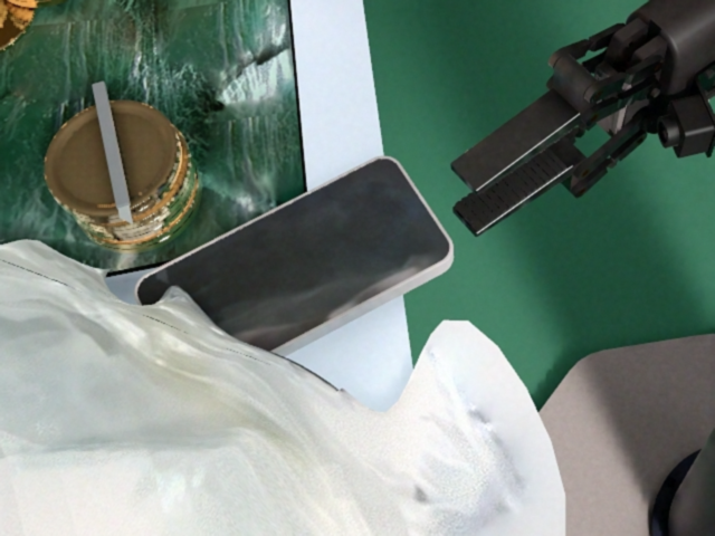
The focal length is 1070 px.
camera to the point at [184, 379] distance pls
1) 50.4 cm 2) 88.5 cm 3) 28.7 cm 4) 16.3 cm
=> 1
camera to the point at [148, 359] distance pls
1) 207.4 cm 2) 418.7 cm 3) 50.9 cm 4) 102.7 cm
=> 3
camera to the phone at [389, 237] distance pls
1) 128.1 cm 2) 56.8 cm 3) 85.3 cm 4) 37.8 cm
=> 2
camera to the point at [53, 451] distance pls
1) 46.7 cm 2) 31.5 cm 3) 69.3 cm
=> 1
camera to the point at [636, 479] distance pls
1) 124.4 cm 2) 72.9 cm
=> 1
